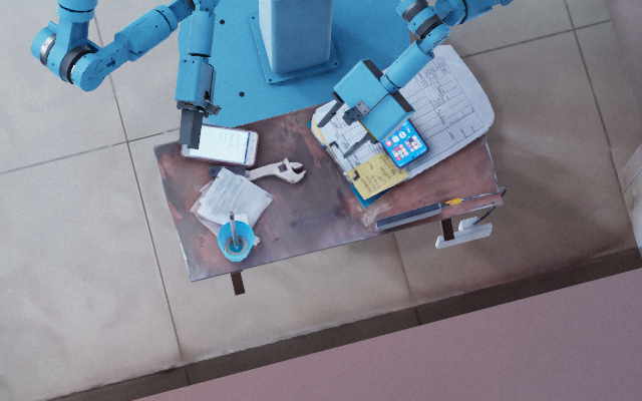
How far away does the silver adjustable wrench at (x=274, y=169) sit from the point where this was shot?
4.59 metres

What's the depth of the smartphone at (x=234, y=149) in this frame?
4.60 metres

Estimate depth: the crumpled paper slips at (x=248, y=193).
4.58 metres

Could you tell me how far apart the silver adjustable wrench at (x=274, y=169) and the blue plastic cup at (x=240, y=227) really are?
0.16 metres

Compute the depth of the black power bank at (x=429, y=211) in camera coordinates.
4.52 metres

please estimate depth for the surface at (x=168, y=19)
4.52 metres

